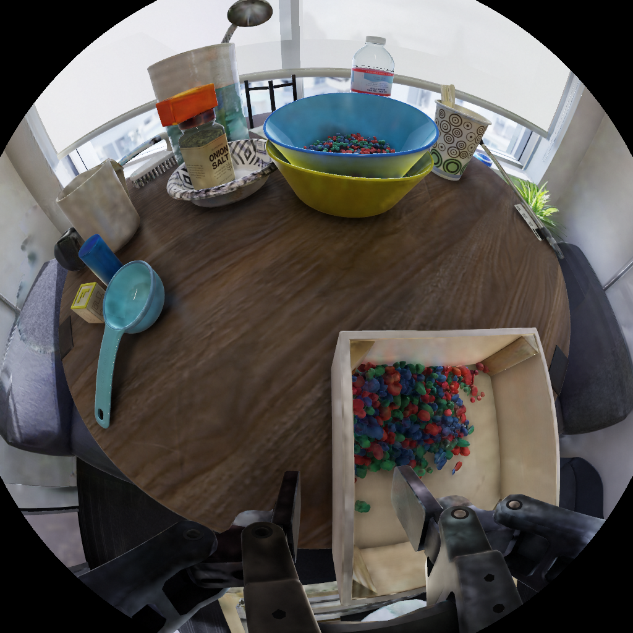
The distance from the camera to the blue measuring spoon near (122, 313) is 17.3 centimeters.
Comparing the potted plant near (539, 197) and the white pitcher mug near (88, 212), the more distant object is the potted plant.
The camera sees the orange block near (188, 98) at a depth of 14.6 centimeters.
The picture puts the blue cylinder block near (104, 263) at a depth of 16.6 centimeters.
